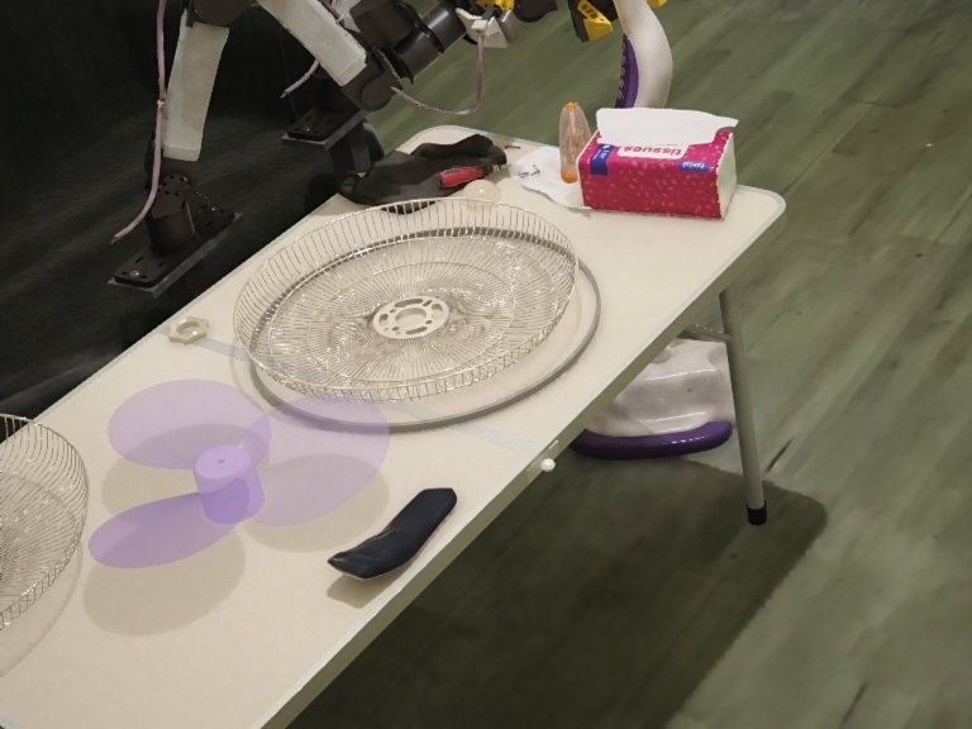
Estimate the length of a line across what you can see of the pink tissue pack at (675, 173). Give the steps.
True span ≈ 21.4 cm
Opposite edges: (577, 173), (736, 174)
Apparent span = √((736 - 577)² + (174 - 173)²) = 159 px
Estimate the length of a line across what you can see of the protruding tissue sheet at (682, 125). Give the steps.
True span ≈ 19.3 cm
Opposite edges: (597, 127), (736, 125)
Apparent span = √((736 - 597)² + (127 - 125)²) = 139 px
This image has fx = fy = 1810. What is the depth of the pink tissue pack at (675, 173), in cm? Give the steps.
Depth = focal length · true span / apparent span = 1810 · 21.4 / 159 = 243.6 cm
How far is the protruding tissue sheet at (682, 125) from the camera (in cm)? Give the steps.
Depth = focal length · true span / apparent span = 1810 · 19.3 / 139 = 251.3 cm
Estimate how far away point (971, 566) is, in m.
2.57
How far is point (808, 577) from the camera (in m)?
2.60
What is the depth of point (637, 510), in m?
2.78
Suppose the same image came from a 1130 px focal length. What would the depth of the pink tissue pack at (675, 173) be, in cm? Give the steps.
Depth = focal length · true span / apparent span = 1130 · 21.4 / 159 = 152.1 cm
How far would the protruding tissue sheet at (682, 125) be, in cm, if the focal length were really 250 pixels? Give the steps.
Depth = focal length · true span / apparent span = 250 · 19.3 / 139 = 34.7 cm
